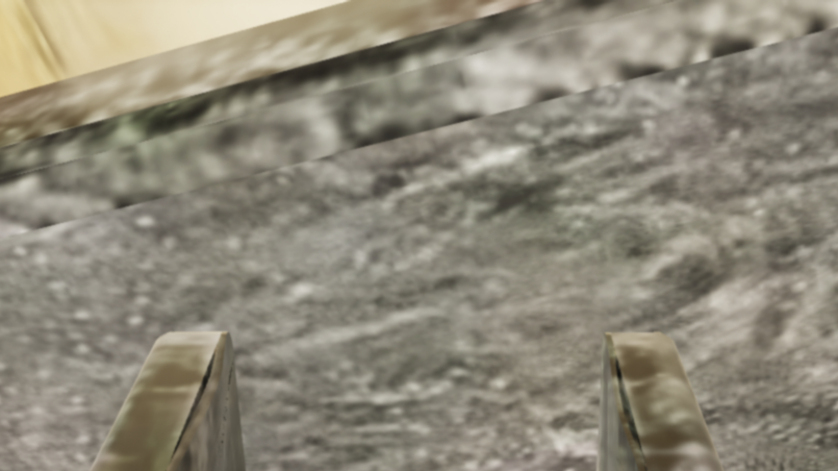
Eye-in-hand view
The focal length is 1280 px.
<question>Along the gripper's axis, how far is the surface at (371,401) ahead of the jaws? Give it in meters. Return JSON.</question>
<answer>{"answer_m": 0.126}</answer>
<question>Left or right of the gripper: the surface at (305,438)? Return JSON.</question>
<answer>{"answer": "left"}</answer>
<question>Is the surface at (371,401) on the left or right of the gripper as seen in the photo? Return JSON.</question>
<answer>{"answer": "left"}</answer>
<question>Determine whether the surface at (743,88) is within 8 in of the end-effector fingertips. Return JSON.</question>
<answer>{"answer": true}</answer>
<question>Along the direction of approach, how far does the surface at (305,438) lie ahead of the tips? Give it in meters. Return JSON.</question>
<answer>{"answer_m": 0.129}</answer>
